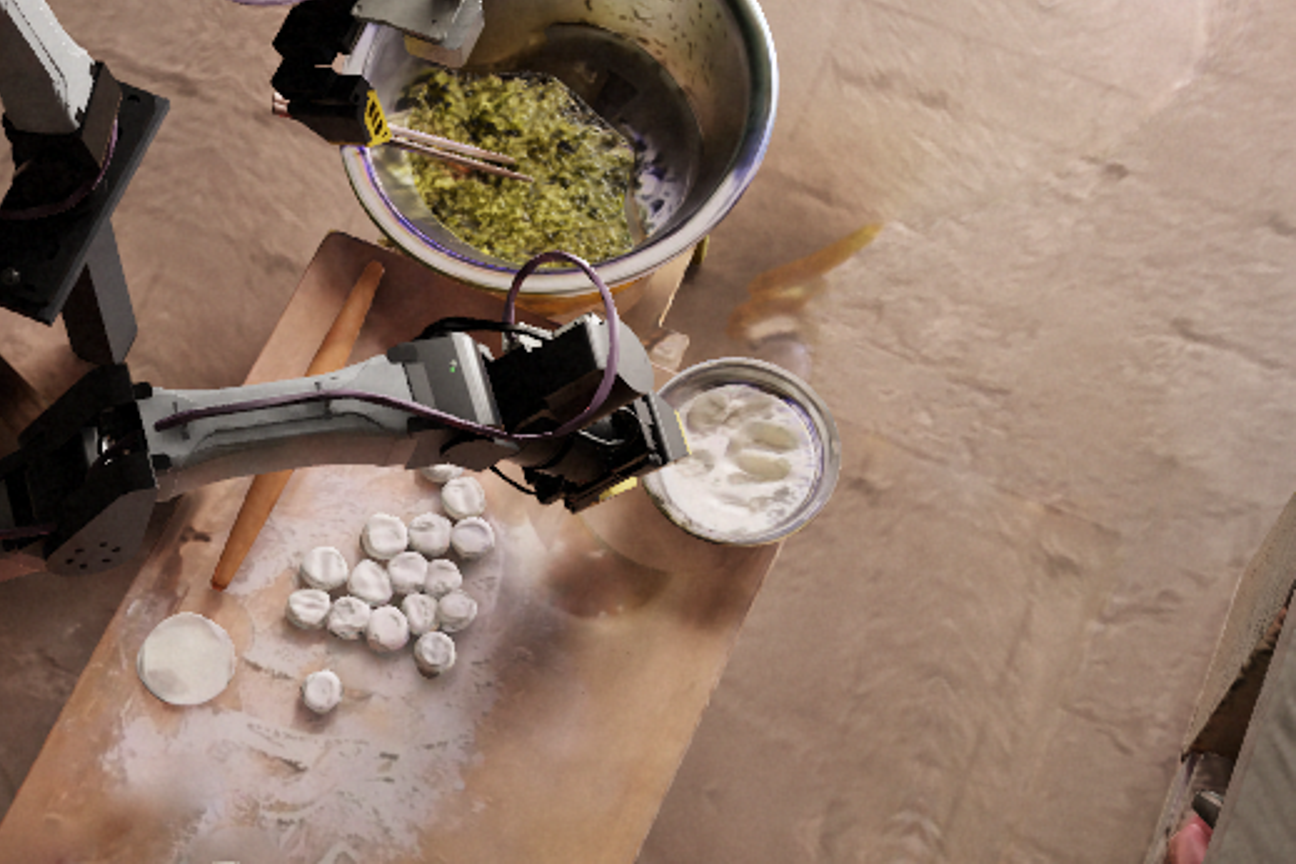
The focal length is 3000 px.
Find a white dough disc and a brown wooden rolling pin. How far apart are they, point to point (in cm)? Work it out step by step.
White dough disc: at (201, 660), depth ≈ 217.7 cm
Brown wooden rolling pin: at (273, 485), depth ≈ 221.2 cm
Difference across the image ≈ 13.6 cm
Depth difference = 221.2 − 217.7 = 3.5 cm
Distance = √(difference across the image² + depth difference²) = √(13.6² + 3.5²) = 14.0 cm
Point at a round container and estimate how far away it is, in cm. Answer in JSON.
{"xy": [660, 103], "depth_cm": 239.7}
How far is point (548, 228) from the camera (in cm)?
232.3
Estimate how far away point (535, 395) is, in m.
1.99
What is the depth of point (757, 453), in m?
2.22
